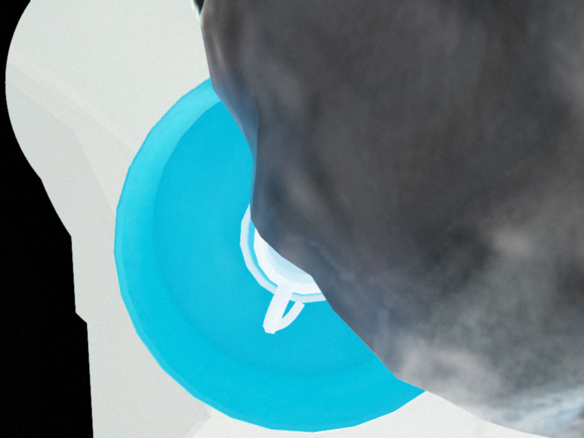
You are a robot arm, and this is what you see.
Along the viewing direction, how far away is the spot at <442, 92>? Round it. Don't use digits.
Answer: Three inches.
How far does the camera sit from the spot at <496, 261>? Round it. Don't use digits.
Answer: Three inches.
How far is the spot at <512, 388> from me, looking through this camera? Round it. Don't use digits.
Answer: Four inches.
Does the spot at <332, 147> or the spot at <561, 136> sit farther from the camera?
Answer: The spot at <332, 147>.
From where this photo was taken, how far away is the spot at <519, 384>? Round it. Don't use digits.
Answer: Four inches.
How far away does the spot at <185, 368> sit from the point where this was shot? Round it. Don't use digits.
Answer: Five inches.
